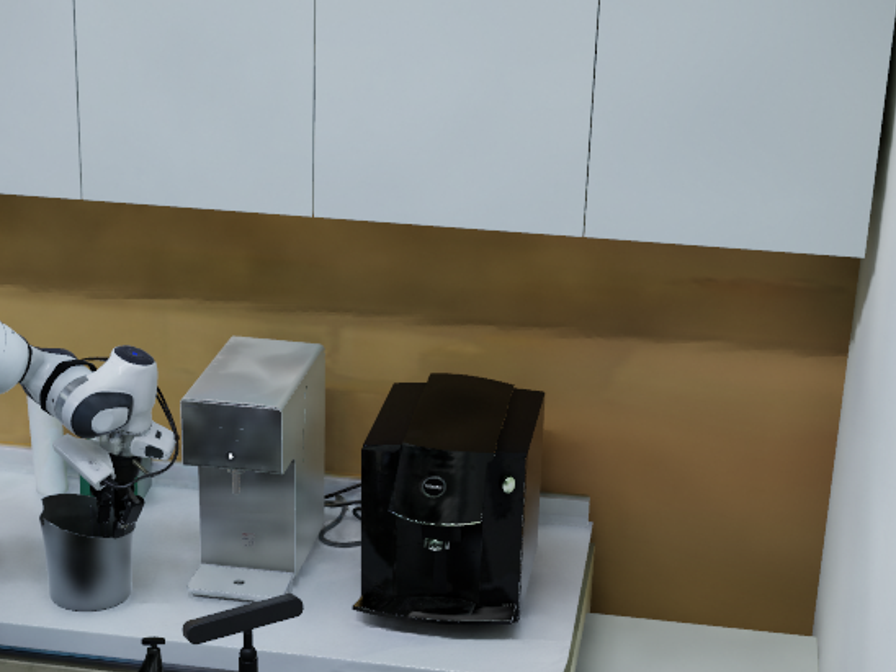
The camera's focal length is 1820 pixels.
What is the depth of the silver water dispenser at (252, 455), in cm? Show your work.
Real size ≈ 42.3 cm
Edges: (252, 338), (252, 568)
Size in the image = 568 - 338 = 230 px
Depth = focal length · real size / size in the image = 1820 · 42.3 / 230 = 334.7 cm
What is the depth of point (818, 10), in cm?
282.2
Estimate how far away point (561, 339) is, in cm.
343.9
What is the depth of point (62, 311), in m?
3.581
